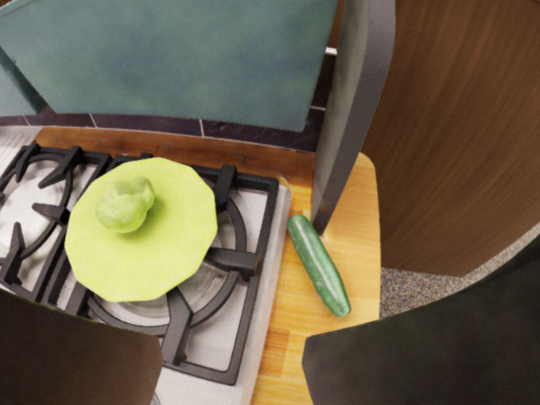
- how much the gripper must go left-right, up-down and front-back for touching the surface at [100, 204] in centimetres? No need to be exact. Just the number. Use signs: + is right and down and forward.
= [-7, -3, 6]
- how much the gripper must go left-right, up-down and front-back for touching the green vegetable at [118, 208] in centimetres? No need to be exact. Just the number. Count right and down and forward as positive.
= [-6, -3, 6]
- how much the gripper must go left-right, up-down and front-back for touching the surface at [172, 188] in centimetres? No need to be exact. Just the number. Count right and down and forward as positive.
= [-4, -3, 10]
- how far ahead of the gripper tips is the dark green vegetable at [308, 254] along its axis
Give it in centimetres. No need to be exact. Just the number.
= 9
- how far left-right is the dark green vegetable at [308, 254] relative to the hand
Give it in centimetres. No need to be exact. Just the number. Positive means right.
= 5
